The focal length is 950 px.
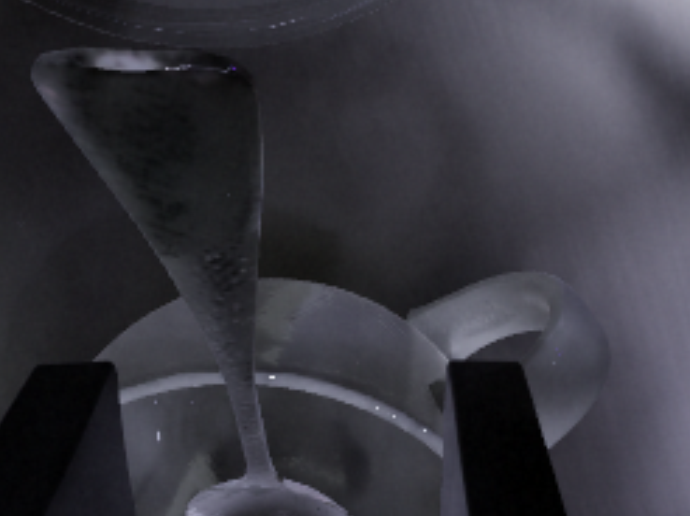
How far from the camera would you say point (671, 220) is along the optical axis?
0.747ft

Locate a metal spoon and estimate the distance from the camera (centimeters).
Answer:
(169,158), 10.1 centimeters

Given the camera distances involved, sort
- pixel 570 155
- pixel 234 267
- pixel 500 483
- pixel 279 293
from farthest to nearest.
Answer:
1. pixel 570 155
2. pixel 279 293
3. pixel 234 267
4. pixel 500 483

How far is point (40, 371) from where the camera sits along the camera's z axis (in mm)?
90

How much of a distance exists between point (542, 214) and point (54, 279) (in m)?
0.12

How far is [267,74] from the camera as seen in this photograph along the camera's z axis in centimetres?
22.3

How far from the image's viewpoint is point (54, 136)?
23.3 cm

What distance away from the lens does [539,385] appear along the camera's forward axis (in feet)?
0.56

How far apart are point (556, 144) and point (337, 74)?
2.11 inches

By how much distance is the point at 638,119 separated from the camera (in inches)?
8.61

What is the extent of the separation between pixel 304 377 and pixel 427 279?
82 mm

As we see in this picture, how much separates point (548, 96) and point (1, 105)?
5.10 inches

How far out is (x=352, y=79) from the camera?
22.2 cm

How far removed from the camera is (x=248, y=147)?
10.0cm

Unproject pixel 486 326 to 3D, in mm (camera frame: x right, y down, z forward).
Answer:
(33, 16, 220)

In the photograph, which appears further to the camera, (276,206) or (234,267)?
(276,206)

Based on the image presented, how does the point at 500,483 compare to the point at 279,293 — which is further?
the point at 279,293

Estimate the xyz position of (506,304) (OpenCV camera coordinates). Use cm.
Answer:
(3.6, 1.0, 21.1)
